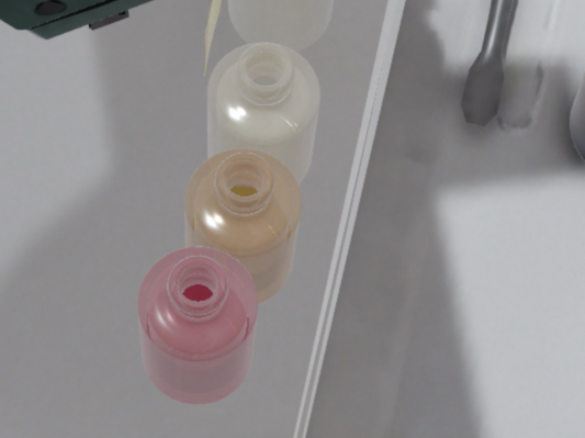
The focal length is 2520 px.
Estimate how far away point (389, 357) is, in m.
0.567
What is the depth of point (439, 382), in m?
0.565
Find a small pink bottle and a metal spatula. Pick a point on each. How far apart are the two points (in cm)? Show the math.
Small pink bottle: at (216, 338), depth ≈ 52.6 cm
Metal spatula: at (474, 96), depth ≈ 58.6 cm
Gap in the image plane ≈ 8.0 cm
Depth gap = 58.6 - 52.6 = 6.0 cm
Distance = √(gap in the image plane² + depth gap²) = √(8.0² + 6.0²) = 10.0 cm
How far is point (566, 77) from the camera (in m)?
0.593
